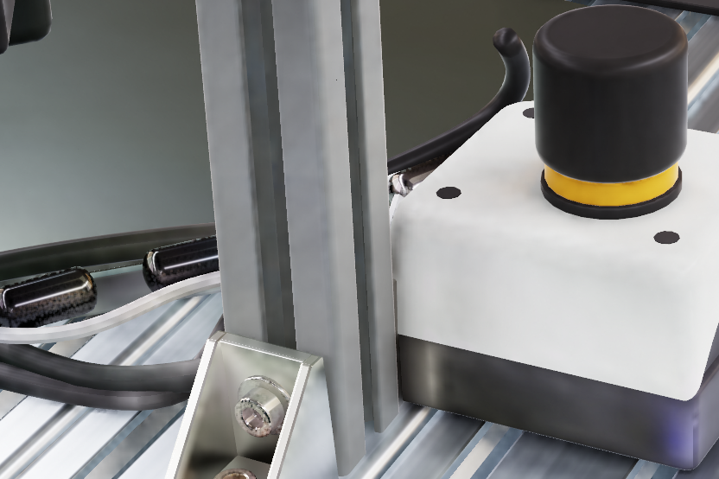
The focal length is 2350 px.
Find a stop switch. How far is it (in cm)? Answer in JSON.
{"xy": [647, 298], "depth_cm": 52.4}
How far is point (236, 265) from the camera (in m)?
0.527
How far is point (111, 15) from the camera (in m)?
0.746
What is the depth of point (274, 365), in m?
0.528
